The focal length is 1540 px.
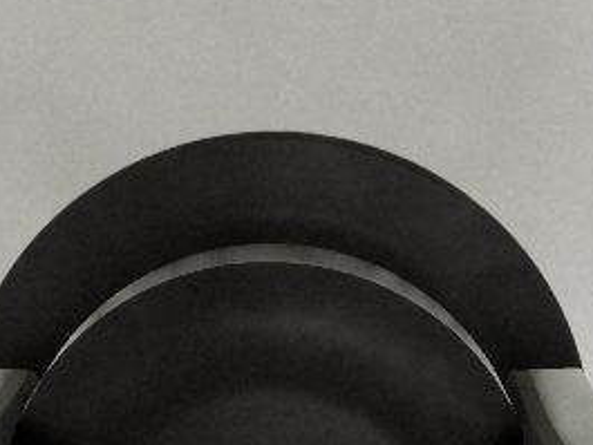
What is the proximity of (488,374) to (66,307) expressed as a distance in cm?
4.2

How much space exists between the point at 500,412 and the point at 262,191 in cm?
3.2

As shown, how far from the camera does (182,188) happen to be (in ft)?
0.46

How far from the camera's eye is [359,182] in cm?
14.1

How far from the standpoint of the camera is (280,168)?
5.56 inches

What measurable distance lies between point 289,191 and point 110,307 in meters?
0.02

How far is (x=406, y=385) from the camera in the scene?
0.12 meters

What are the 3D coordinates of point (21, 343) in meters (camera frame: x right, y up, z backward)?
(-0.026, -0.011, -0.143)

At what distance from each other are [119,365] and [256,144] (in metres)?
0.03

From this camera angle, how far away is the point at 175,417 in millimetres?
119

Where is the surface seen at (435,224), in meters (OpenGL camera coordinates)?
(0.013, 0.000, -0.142)

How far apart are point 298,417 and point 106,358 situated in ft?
0.05

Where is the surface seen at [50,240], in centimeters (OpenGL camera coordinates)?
(-2.3, -0.2, -14.3)

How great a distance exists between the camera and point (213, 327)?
11.9 centimetres

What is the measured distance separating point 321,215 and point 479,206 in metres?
0.01

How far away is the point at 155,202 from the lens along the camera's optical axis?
0.464 feet

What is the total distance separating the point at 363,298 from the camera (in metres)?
0.12

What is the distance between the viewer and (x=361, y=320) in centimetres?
12.0
